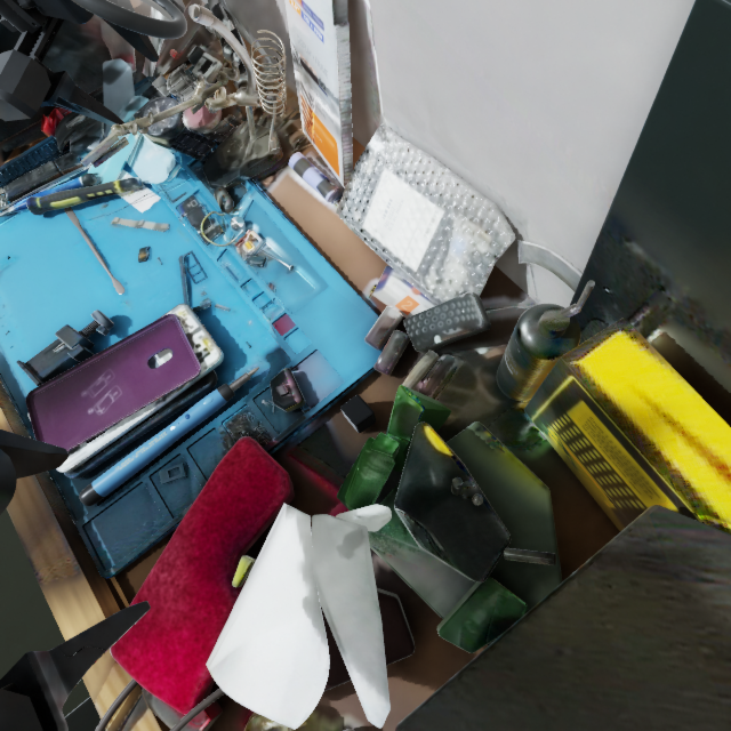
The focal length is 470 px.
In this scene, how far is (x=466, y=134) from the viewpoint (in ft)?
1.042

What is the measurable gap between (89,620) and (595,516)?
0.373 m

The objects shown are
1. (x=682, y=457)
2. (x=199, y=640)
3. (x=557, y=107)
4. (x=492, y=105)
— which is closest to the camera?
(x=682, y=457)

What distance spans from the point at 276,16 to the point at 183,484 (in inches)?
16.88

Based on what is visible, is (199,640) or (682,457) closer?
(682,457)

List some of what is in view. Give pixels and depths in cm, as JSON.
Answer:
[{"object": "dark green container", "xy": [490, 560], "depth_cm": 26.0}, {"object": "white paper", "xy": [251, 667], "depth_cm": 26.3}, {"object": "purple phone back cover", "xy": [72, 396], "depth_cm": 40.6}]

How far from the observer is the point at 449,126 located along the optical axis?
0.328 m

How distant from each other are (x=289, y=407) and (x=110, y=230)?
28.8 cm

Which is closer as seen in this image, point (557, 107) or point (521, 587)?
point (557, 107)

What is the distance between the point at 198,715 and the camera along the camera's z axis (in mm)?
311

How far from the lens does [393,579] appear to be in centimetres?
34.4

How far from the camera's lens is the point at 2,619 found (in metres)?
0.685

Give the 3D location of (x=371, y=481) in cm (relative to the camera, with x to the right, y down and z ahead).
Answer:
(0.4, 7.4, 29.8)

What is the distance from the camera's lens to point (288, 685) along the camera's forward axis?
10.03 inches

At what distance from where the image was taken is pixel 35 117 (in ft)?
1.787

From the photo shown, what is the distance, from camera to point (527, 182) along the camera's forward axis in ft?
0.982

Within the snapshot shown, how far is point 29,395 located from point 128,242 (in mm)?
177

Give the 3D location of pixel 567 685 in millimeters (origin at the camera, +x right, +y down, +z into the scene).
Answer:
(77, 123, 180)
